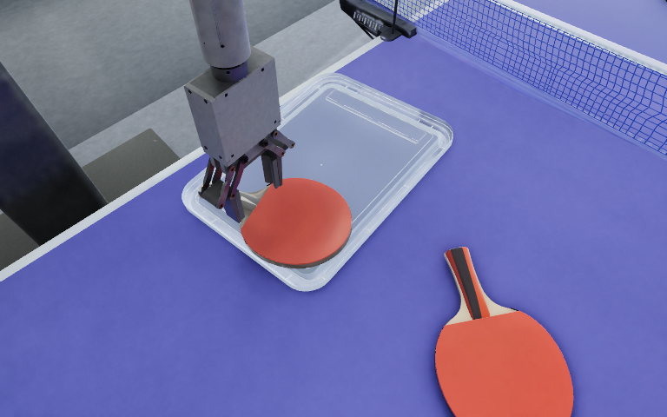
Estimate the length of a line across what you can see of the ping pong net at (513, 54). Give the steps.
True size: about 14.6 cm
Edge pixels: (502, 83), (532, 8)
Apparent size = sqrt((532 - 502)^2 + (83 - 8)^2) = 81 px
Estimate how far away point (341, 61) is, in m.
0.981
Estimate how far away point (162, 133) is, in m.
2.006
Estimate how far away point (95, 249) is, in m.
0.752
